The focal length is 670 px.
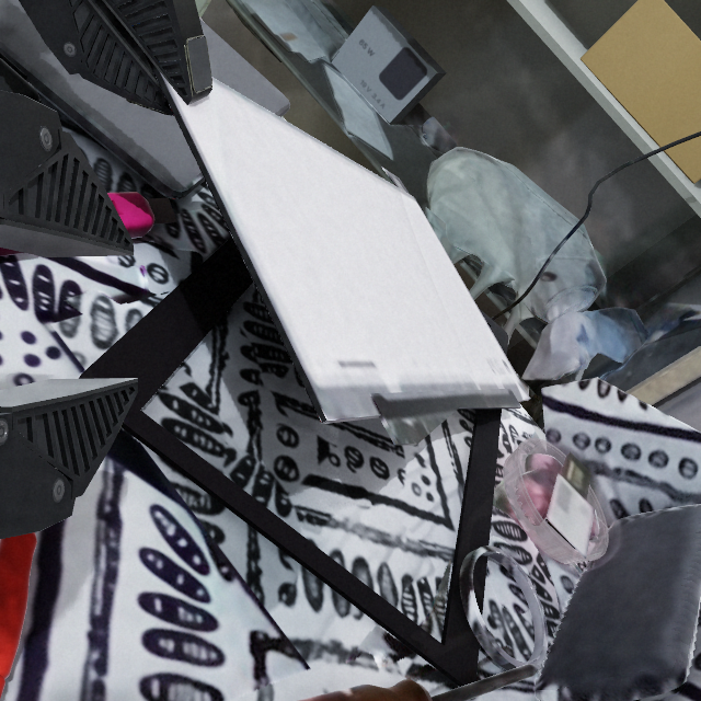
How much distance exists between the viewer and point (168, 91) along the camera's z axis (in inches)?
10.97

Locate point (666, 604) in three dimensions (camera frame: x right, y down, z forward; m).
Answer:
(0.167, 0.134, 0.355)

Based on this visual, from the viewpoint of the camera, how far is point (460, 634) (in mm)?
330

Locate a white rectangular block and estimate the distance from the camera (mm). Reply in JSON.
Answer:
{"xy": [564, 518], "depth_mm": 429}

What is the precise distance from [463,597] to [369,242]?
0.203 metres

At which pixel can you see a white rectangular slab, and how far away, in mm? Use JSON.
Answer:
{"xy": [370, 357], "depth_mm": 309}

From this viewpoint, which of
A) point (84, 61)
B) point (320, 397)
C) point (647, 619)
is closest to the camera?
point (320, 397)

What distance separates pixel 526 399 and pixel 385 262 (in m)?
0.187

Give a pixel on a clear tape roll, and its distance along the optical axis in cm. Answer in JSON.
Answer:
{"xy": [541, 630], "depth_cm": 36.9}

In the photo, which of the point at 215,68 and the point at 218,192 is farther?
the point at 215,68

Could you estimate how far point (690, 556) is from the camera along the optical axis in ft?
1.271

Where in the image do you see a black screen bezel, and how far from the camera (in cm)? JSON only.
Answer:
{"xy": [148, 344], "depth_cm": 31.1}

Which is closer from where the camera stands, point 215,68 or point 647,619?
point 647,619

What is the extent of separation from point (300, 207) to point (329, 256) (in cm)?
2.9

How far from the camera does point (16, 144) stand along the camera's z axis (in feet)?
0.462

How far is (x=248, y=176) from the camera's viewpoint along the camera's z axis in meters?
0.300

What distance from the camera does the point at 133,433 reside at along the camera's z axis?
0.915 ft

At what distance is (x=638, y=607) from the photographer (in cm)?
36.4

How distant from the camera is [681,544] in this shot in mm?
403

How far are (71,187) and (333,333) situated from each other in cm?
14.2

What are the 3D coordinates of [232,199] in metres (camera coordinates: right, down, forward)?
(-0.048, -0.062, 0.275)
